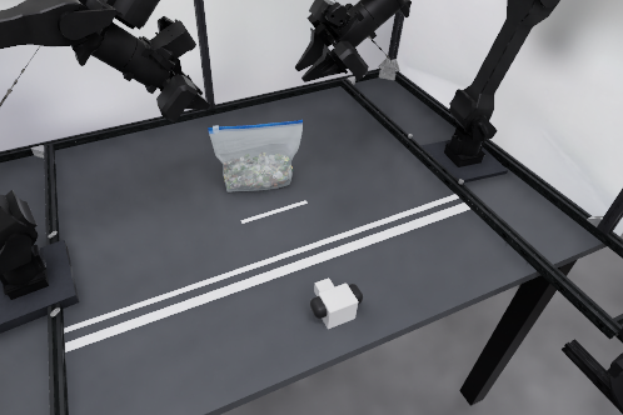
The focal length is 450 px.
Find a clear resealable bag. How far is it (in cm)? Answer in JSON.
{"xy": [258, 148], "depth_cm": 93.4}
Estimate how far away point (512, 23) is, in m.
0.843
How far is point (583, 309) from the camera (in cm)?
74.5
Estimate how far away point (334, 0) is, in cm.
116.2
